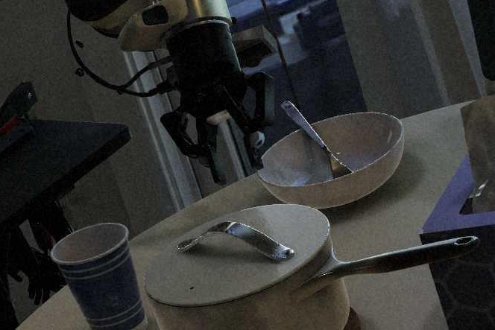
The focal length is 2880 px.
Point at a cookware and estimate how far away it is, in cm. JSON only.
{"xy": [224, 249], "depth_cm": 299.7}
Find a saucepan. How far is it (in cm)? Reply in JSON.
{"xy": [288, 311], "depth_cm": 291.2}
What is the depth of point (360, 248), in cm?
319.7
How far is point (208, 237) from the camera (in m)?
3.039
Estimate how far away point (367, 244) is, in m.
3.200
